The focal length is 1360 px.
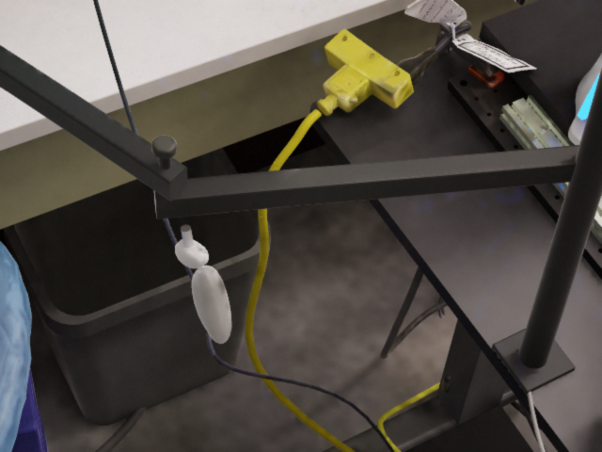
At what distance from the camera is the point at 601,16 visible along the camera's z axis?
151.1 cm

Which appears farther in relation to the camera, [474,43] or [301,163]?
[301,163]

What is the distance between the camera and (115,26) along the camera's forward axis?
58.97 inches

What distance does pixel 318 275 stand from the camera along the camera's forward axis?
7.751ft

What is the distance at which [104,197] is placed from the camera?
205.4 cm

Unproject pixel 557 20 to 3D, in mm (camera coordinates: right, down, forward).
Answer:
(283, -227, 1504)

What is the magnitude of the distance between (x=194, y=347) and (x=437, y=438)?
39.8 centimetres

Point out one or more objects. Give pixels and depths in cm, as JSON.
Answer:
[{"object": "yellow cord", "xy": [289, 151], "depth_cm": 145.9}]

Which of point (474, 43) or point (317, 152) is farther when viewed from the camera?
point (317, 152)

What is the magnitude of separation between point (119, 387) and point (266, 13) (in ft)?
2.54

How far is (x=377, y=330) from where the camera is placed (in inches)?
90.67

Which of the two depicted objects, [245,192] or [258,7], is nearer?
[245,192]

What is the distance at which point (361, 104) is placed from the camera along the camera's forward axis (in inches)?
58.44

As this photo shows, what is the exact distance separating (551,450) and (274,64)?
93.1 centimetres

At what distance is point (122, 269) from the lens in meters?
2.21

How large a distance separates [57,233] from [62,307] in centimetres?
18.7

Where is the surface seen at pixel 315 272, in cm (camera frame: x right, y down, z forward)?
(2.5, 8.1, 236.6)

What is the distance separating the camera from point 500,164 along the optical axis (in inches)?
41.85
